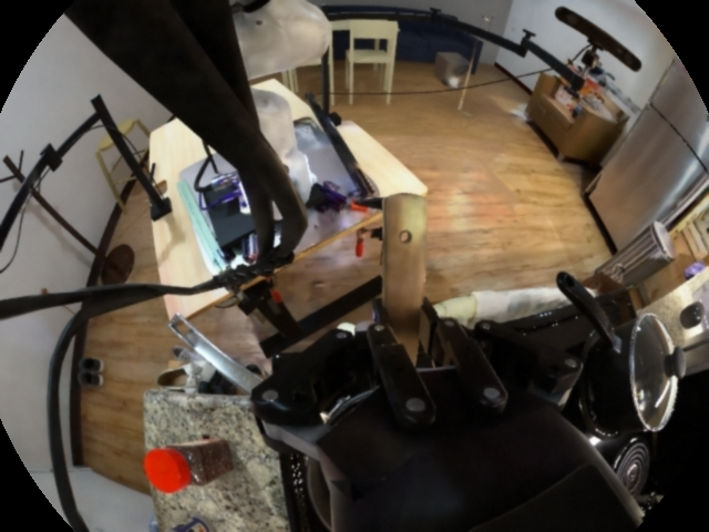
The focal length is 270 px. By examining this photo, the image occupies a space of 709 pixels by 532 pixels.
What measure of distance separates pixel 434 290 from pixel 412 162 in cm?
102.9

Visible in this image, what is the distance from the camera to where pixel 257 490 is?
284 millimetres

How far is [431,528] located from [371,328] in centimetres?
9.8

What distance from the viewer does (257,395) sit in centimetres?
7.8

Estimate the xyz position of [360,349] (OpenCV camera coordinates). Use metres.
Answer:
(0.003, 0.038, 0.117)

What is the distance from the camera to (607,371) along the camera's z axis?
260 millimetres

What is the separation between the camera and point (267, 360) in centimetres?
118.1

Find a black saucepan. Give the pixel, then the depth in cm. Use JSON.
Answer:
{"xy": [615, 367], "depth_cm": 24.6}

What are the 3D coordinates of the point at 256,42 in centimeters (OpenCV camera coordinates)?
(-12.3, -27.9, 23.4)

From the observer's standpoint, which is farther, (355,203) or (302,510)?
(355,203)

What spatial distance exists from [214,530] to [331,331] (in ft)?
1.543

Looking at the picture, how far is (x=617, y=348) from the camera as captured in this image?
0.827ft

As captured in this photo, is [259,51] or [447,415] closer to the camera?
[447,415]

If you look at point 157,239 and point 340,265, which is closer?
point 157,239

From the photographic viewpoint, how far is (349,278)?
139.7 cm

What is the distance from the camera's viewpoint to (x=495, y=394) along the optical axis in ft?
0.224

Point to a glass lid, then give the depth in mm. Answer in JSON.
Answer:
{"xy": [639, 364], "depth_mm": 208}

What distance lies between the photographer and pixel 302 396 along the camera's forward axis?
3.13 inches

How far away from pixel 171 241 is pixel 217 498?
22.49 inches
